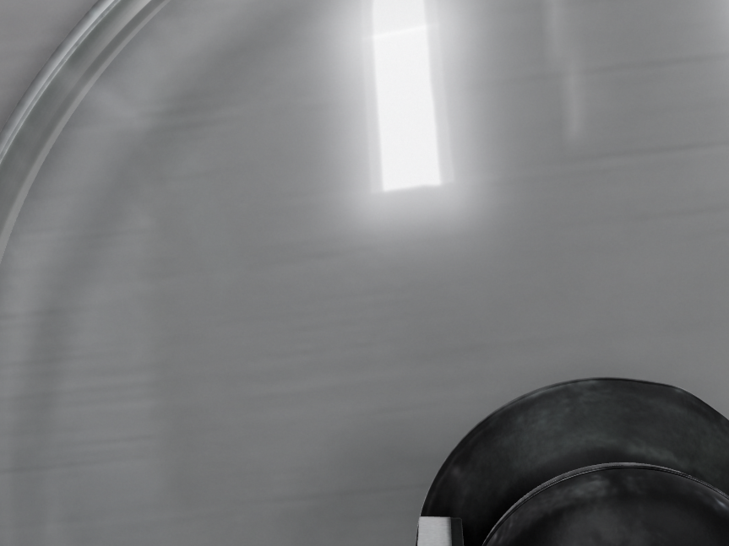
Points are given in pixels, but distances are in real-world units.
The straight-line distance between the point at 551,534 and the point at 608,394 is 2.9 cm.
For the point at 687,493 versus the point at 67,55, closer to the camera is the point at 687,493.
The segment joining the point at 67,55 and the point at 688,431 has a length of 11.9 cm.
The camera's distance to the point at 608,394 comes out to 15.9 cm.
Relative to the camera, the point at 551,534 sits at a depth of 13.9 cm.
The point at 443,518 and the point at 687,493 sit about 3.6 cm from each other.
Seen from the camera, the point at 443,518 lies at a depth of 15.5 cm.
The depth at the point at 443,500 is 16.3 cm.
